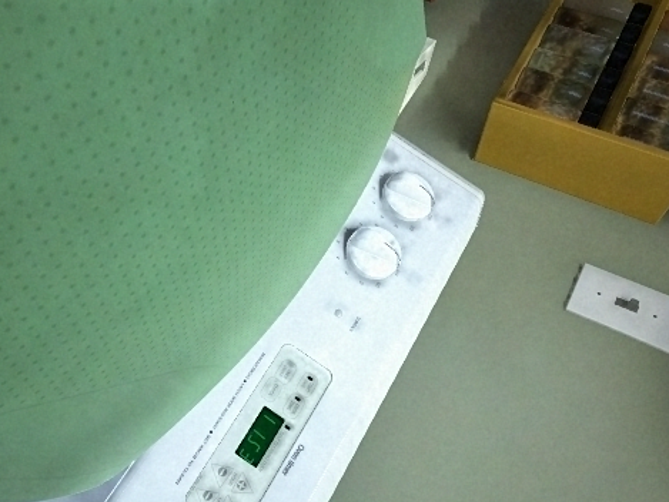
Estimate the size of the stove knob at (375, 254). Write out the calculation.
Real size ≈ 5.1 cm
Opposite edges: (353, 232), (393, 272)
Apparent size = √((393 − 353)² + (272 − 232)²) = 57 px
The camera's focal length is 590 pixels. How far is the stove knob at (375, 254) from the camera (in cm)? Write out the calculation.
Distance from the camera = focal length × real size ÷ apparent size = 590 × 5.1 ÷ 57 = 52.8 cm
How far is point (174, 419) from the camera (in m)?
0.212
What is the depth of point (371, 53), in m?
0.155
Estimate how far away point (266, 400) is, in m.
0.476
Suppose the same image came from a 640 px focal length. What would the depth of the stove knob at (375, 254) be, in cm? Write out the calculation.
Distance from the camera = focal length × real size ÷ apparent size = 640 × 5.1 ÷ 57 = 57.3 cm
